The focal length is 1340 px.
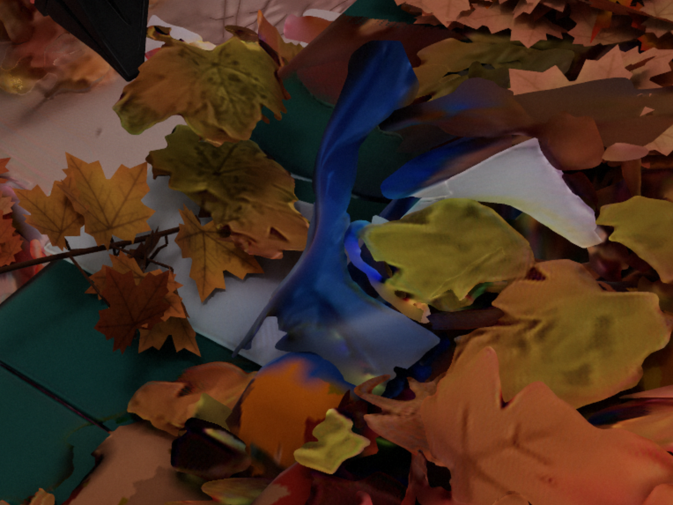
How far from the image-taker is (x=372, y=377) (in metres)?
0.720

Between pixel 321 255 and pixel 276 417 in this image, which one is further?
pixel 321 255

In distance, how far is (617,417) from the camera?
0.687m

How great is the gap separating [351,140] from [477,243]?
0.332ft

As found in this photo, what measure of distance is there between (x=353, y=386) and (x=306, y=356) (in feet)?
0.101

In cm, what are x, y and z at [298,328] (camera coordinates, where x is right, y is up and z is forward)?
(-2.1, -4.2, 73.4)

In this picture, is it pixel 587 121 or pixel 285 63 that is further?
pixel 285 63

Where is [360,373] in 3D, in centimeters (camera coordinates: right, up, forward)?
(1.3, -6.5, 72.1)

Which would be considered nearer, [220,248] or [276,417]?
[276,417]

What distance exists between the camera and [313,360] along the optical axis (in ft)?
2.371

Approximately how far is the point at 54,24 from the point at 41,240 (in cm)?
48.1

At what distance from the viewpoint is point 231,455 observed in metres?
0.725

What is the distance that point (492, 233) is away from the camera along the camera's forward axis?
2.566 feet

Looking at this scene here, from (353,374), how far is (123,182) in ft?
0.686

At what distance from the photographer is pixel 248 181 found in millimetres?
877

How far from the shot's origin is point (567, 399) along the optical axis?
2.294ft

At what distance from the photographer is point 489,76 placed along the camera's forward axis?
0.976m
